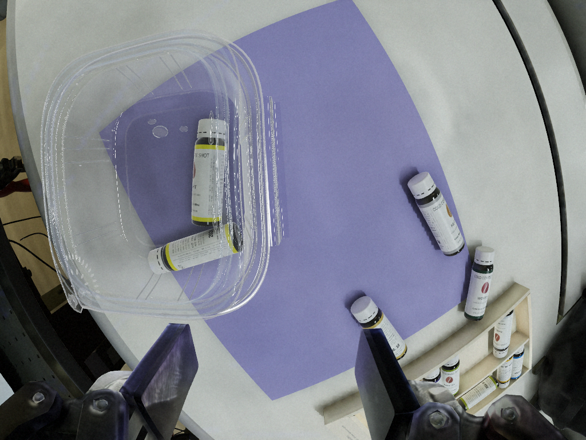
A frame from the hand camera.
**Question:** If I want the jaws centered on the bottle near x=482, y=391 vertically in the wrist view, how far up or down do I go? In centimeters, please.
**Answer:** Roughly 22.9 cm down.

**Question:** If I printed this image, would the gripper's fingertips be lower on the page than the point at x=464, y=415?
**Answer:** No.

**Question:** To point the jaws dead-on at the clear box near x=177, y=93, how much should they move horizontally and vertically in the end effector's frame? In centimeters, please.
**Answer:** 5.3 cm left and 10.0 cm up to line up with the clear box near x=177, y=93.

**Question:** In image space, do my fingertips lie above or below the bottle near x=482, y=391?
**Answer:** In the picture, the fingertips are above the bottle near x=482, y=391.

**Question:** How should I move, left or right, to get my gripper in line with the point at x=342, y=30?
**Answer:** The answer is right.

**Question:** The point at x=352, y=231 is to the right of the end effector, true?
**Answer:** Yes

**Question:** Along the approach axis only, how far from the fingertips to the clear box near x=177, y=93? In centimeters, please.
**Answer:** The clear box near x=177, y=93 is 5.1 cm ahead.

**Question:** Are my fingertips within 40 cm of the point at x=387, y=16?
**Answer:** Yes

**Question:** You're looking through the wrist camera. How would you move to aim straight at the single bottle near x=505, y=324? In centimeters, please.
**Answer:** You'd go 25.7 cm right and 10.8 cm down.

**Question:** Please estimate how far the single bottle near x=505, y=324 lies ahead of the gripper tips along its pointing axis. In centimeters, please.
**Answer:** It's 12.1 cm.

